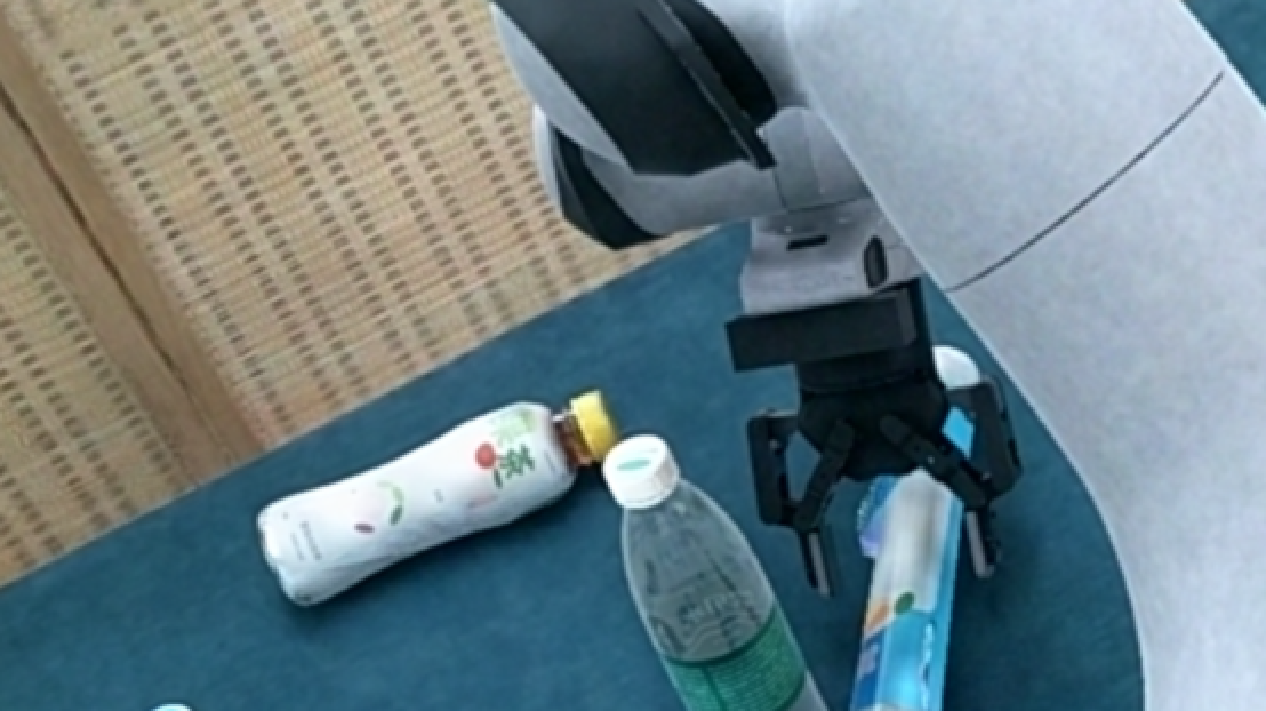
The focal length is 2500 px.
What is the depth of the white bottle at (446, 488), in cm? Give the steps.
True size: about 20.1 cm
Endpoints: (270, 563), (582, 432)
Apparent size = sqrt((582 - 270)^2 + (563 - 432)^2) = 338 px
Distance = focal length * true size / apparent size = 2500 * 20.1 / 338 = 148.7 cm
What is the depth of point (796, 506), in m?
1.352
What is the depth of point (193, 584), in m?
1.581
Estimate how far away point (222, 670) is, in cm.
151.4
